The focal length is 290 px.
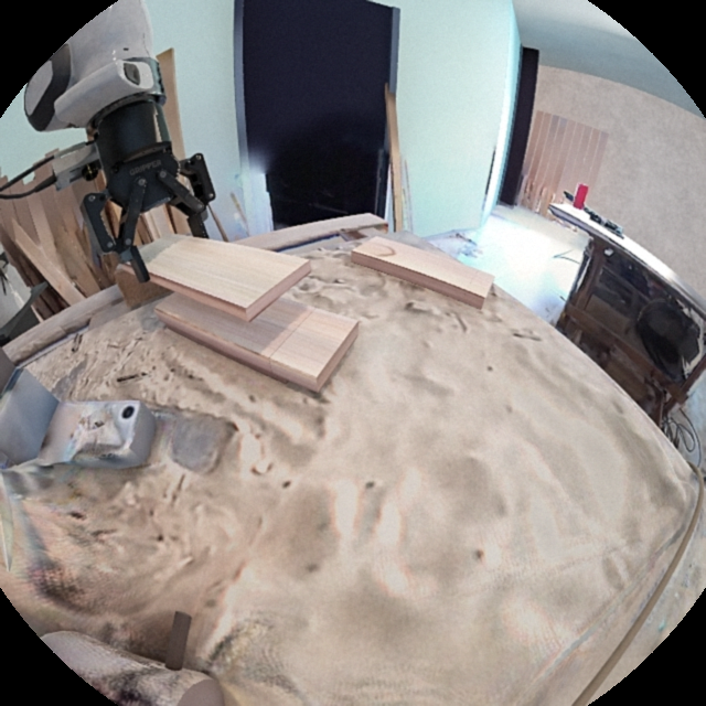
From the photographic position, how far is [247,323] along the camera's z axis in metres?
0.255

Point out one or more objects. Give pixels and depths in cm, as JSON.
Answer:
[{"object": "short wooden block", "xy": [386, 250], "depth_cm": 39.9}]

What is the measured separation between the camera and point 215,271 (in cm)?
21.5

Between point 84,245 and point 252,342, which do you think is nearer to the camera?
point 252,342

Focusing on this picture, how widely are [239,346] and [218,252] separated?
0.310ft

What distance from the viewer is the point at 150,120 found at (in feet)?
0.509

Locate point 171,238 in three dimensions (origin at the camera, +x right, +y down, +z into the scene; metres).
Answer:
(-0.213, -0.134, 0.279)

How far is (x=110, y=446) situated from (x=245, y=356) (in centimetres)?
14.0

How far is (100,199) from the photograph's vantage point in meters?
0.165

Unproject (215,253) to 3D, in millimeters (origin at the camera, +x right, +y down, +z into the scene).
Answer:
(-128, -93, 241)

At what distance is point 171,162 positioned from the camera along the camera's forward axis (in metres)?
0.209

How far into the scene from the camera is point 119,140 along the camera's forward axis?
0.475ft

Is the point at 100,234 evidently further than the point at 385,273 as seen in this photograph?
No

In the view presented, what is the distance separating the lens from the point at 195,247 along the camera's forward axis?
9.99 inches

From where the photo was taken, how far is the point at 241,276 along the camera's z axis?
0.209 metres

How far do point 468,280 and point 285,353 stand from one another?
25.4 cm

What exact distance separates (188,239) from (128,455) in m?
0.228

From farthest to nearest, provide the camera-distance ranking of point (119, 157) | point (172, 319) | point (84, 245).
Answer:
point (84, 245), point (172, 319), point (119, 157)
